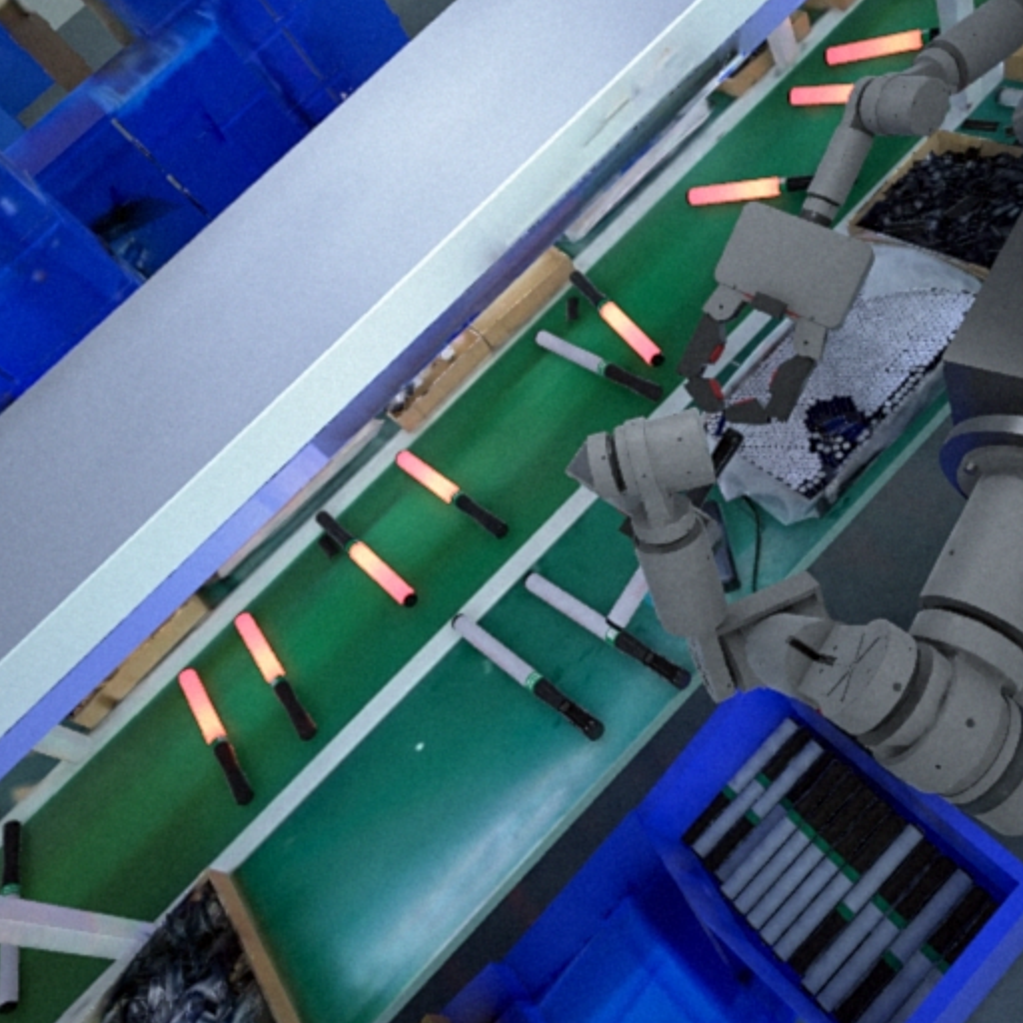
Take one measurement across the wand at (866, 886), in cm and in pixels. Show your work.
True size ≈ 32.6 cm
Endpoints: (793, 970), (918, 827)
Apparent size = √((918 − 793)² + (970 − 827)²) = 190 px
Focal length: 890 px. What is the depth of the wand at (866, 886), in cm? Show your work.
Distance = focal length × true size / apparent size = 890 × 32.6 / 190 = 152.7 cm
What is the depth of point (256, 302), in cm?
121.4
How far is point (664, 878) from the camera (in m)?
1.519
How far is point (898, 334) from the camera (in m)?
1.360
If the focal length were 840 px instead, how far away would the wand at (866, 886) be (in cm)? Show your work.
Distance = focal length × true size / apparent size = 840 × 32.6 / 190 = 144.1 cm
